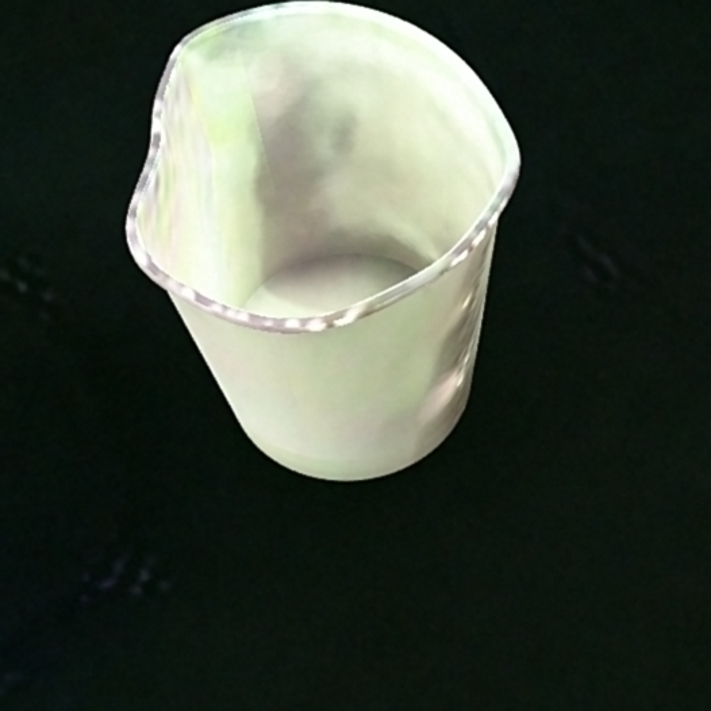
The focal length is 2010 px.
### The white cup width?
0.069 m, roughly.

